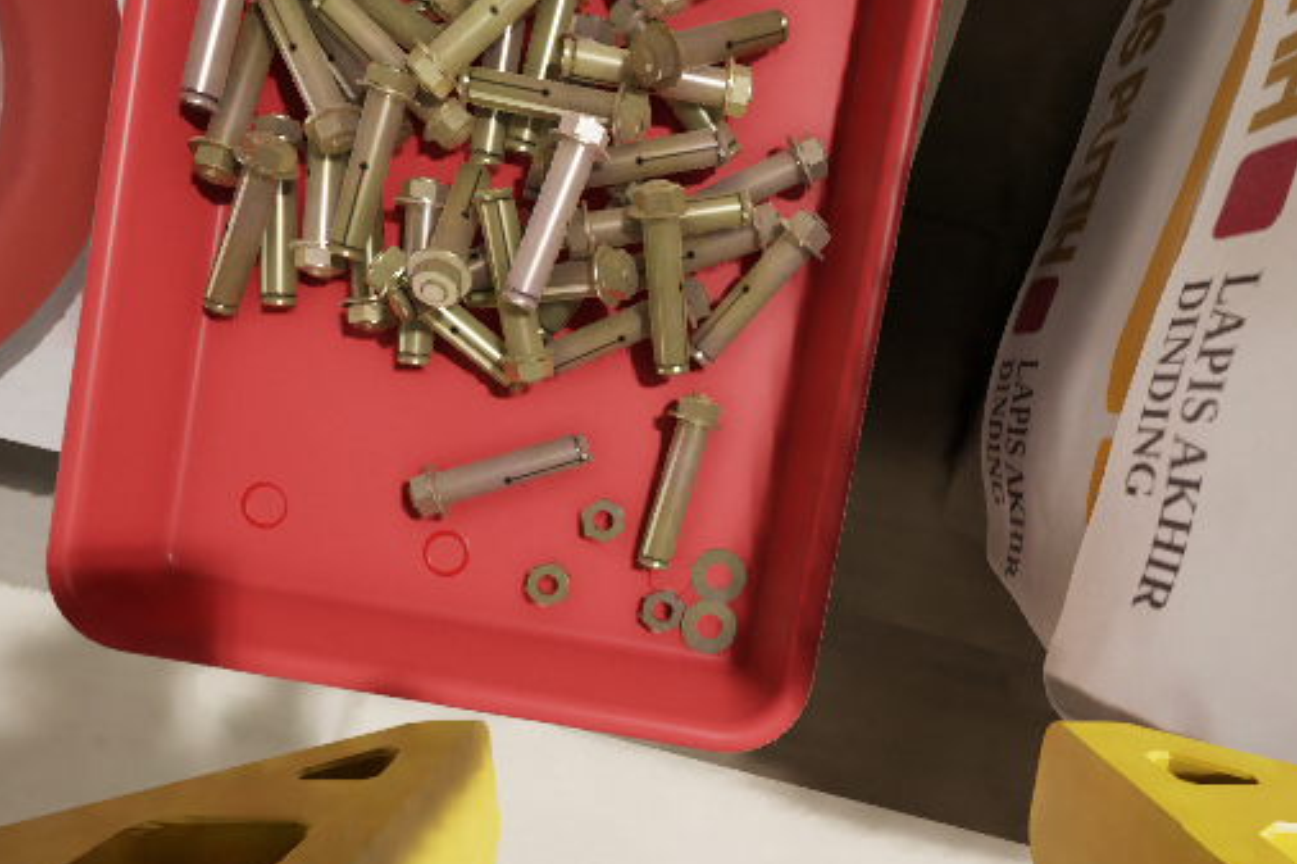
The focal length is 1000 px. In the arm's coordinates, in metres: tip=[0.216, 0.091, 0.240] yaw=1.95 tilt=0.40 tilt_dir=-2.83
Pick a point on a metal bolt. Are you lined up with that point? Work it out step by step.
Metal bolt: at (454, 488)
Going straight down, the gripper lands at: (706, 509)
Error right in the image ~ -0.083 m
Error up in the image ~ 0.008 m
Image right, in the arm's axes = (cos(yaw), sin(yaw)) = (cos(1.95), sin(1.95)) = (-0.370, 0.929)
Image up, in the arm's axes = (-sin(yaw), cos(yaw)) = (-0.929, -0.370)
Move = error right * image right + error up * image up = -0.083 * (-0.370, 0.929) + 0.008 * (-0.929, -0.370) = (0.023, -0.080) m
Target = tip + move = (0.216, 0.091) + (0.023, -0.080) = (0.239, 0.011) m
Length of the move = sqrt(0.023**2 + (-0.080)**2) = 0.083 m
Lined up (within 0.02 m)? 0.083 >= 0.02, so no
